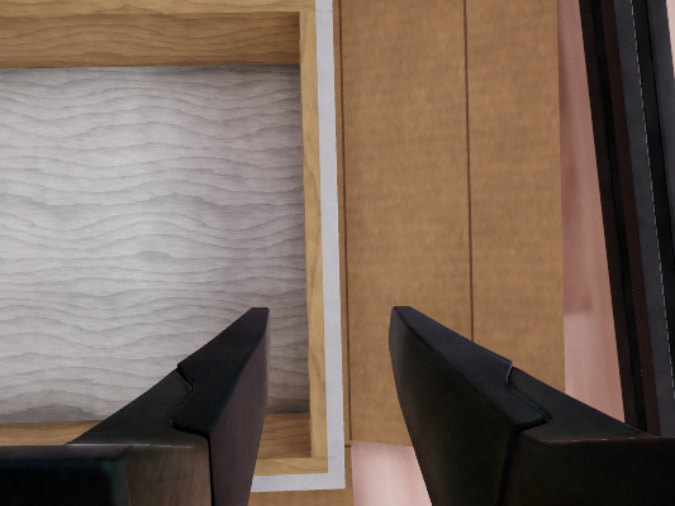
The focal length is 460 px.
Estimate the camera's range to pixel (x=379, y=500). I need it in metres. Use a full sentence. The depth of pixel (x=379, y=500) is 0.186 m.
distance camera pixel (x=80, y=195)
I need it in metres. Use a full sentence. From the lens, pixel (x=80, y=195) is about 0.171 m away.
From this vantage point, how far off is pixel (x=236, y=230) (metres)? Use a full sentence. The distance between the camera and pixel (x=236, y=230) comes out to 0.175 m.
